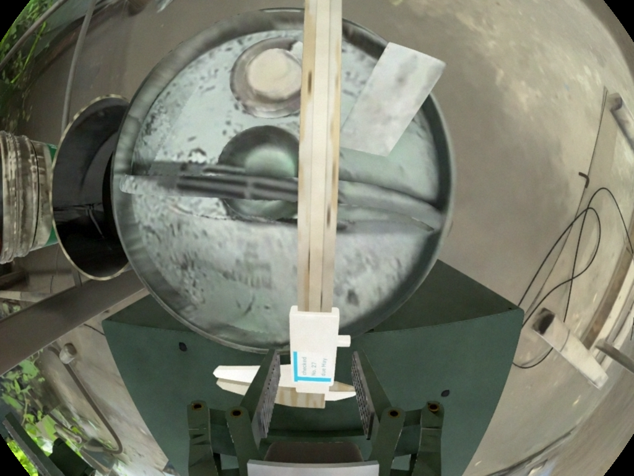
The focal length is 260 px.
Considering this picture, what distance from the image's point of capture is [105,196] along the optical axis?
43.8cm

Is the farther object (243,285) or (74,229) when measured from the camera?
(74,229)

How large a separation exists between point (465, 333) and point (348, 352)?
0.411 ft

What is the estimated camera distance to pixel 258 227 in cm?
18.8

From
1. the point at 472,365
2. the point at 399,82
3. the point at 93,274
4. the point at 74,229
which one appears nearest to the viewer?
the point at 399,82

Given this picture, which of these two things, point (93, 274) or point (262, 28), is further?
point (93, 274)

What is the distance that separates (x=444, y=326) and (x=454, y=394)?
106 millimetres

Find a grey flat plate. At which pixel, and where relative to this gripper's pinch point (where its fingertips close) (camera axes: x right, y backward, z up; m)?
(389, 108), offset (0.050, 0.018, 0.180)

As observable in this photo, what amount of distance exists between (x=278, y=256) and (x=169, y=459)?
476 mm

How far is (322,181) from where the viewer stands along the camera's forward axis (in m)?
0.138

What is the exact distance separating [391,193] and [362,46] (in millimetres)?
123

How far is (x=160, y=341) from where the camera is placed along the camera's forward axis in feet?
0.807

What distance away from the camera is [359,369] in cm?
14.5

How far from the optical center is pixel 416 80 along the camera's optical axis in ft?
0.471

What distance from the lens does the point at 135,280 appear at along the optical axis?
0.547 meters

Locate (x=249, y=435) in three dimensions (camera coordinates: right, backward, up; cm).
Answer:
(-2.7, -8.1, -8.1)

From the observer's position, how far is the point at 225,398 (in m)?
0.252

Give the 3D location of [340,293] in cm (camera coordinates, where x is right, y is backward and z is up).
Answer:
(1.8, -19.2, -4.2)
